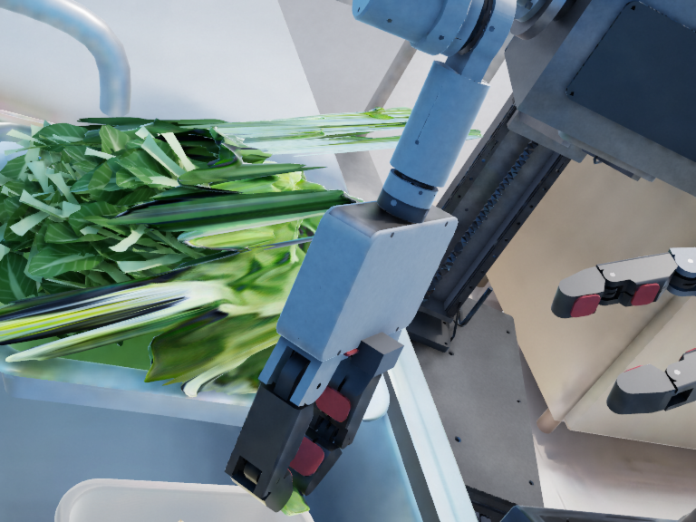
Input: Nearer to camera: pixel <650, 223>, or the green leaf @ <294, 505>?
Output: Going with the green leaf @ <294, 505>.
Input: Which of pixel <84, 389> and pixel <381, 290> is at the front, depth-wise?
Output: Pretty sure it's pixel <381, 290>.
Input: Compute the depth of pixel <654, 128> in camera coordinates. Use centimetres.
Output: Depth: 128.2 cm.
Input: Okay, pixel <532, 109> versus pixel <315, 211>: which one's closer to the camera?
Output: That's pixel <315, 211>.
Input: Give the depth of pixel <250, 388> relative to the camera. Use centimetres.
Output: It's roughly 94.6 cm from the lens.
